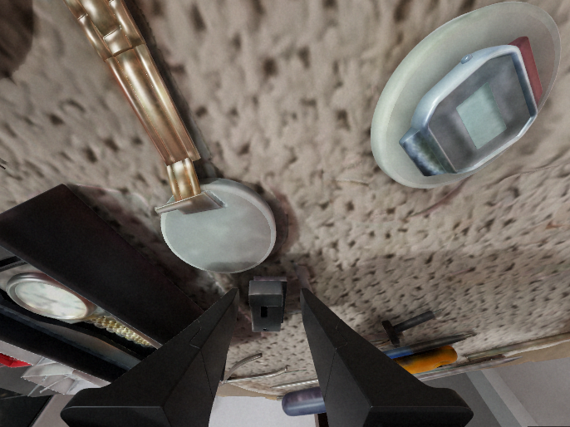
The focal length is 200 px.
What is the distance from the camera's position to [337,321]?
0.086 m

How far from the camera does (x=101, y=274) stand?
8.3cm

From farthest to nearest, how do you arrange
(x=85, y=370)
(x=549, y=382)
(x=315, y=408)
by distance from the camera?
(x=549, y=382) > (x=315, y=408) > (x=85, y=370)

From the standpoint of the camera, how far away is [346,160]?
0.091 metres

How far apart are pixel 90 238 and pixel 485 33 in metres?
0.163

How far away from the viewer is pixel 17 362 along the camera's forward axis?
10.09 inches

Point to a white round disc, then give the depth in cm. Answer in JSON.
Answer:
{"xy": [230, 238], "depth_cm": 9.7}

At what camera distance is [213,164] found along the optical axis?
0.282 feet

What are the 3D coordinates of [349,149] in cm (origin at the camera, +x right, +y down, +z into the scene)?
(2.7, -2.7, 8.9)

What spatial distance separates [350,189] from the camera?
0.326 feet

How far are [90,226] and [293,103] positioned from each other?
107 mm

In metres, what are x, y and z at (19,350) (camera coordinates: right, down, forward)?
(-0.287, 0.147, 0.182)

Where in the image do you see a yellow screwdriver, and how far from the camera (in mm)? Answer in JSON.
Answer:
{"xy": [439, 358], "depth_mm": 187}

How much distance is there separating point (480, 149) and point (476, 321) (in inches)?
7.48

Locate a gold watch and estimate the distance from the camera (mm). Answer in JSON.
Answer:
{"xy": [84, 3], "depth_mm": 54}

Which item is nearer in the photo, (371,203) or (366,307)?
(371,203)

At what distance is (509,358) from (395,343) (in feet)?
0.481

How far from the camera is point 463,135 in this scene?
0.072m

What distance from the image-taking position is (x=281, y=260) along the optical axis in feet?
0.400

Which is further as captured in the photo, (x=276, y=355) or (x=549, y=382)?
(x=549, y=382)

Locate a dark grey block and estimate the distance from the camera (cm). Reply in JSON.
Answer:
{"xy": [262, 304], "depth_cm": 12.0}
